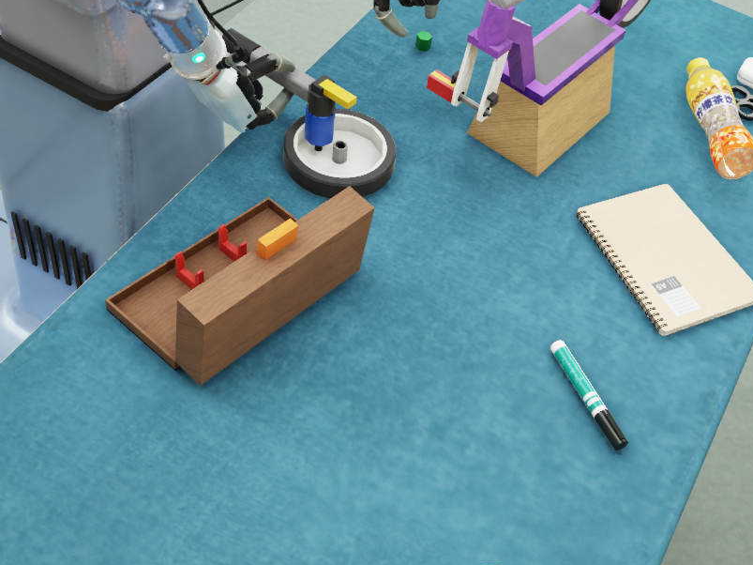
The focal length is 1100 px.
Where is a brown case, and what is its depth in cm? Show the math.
Pixel: (246, 286)
Edge pixels: (147, 346), (369, 202)
Size in pixels = sqrt((369 - 147)^2 + (346 - 202)^2) = 265 px
Real size: about 27.7 cm
Distance from the camera = focal length * real size / size in pixels = 1100 * 27.7 / 265 = 115.0 cm
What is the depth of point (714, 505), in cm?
211.2
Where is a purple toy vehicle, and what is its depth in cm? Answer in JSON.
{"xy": [539, 96], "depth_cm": 135.3}
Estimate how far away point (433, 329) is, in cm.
125.0
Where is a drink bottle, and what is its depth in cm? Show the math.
Pixel: (722, 109)
Edge pixels: (701, 125), (737, 109)
Size in pixels = sqrt((737 - 701)^2 + (125 - 109)^2) = 39 px
Real size: about 5.3 cm
Distance from the camera = focal length * real size / size in pixels = 1100 * 5.3 / 39 = 149.5 cm
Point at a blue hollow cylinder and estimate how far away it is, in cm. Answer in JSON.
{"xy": [324, 126], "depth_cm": 134.8}
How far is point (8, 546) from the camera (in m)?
1.008
